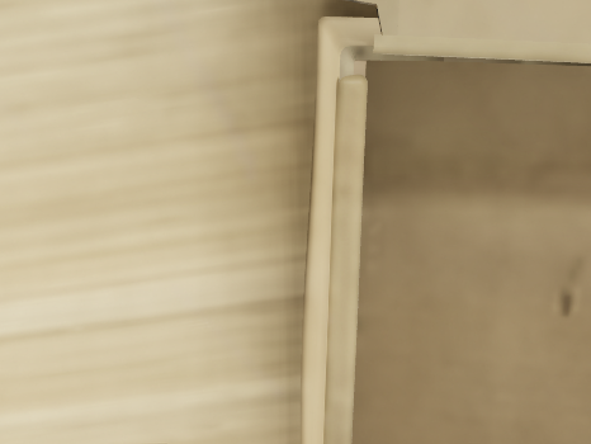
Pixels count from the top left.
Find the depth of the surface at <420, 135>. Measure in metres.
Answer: 0.312 m
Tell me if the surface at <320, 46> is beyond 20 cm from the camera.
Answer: yep
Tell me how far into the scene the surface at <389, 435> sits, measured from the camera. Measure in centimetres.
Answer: 34.0 cm
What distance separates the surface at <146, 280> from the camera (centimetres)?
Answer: 33.0 cm
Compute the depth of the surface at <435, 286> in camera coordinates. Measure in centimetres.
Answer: 32.4 cm
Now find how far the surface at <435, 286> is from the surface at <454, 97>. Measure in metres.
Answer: 0.062 m
